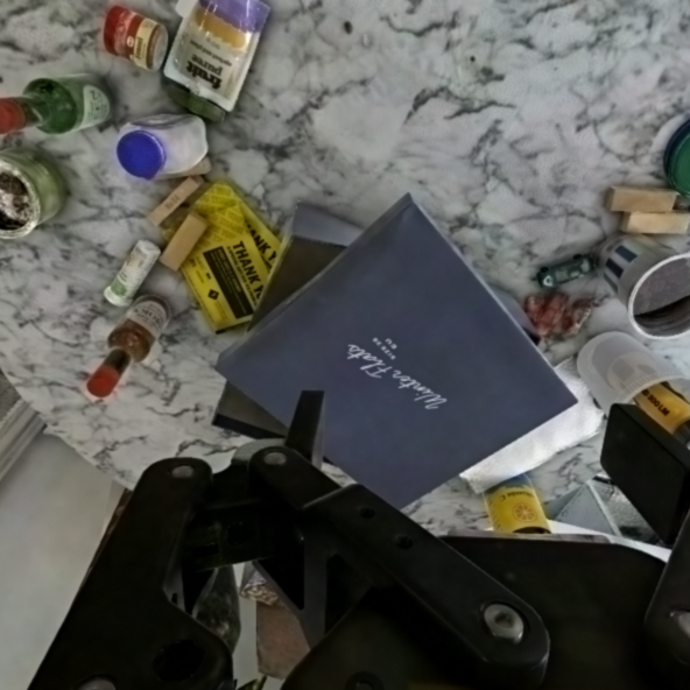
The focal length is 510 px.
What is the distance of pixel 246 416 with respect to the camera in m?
0.665

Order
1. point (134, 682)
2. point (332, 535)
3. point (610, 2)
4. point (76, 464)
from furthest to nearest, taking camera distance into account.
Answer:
point (76, 464) > point (610, 2) > point (332, 535) > point (134, 682)

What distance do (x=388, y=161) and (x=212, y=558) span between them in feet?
1.791

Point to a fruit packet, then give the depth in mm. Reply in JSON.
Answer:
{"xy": [212, 65], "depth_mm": 511}

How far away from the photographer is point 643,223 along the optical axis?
1.985 ft

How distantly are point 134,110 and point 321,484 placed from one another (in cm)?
58.1

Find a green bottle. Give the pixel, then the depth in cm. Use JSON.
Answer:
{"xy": [54, 98], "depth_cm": 45.3}

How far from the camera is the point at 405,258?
48.6 cm

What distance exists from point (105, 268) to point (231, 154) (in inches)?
8.89

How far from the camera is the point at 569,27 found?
0.513 metres

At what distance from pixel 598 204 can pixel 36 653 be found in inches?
53.70

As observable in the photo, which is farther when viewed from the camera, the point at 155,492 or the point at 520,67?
the point at 520,67

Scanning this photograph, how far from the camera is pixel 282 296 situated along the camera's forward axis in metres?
0.663

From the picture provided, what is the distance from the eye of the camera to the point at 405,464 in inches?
24.73

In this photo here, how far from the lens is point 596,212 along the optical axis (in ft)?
2.014

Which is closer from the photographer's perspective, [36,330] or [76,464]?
[36,330]

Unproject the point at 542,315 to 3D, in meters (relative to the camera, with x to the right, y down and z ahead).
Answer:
(0.265, -0.040, 0.675)

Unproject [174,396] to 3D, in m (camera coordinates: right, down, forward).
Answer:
(-0.252, 0.076, 0.756)

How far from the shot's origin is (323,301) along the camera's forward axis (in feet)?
1.658

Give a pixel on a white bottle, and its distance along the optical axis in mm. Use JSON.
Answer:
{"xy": [187, 140], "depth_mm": 483}
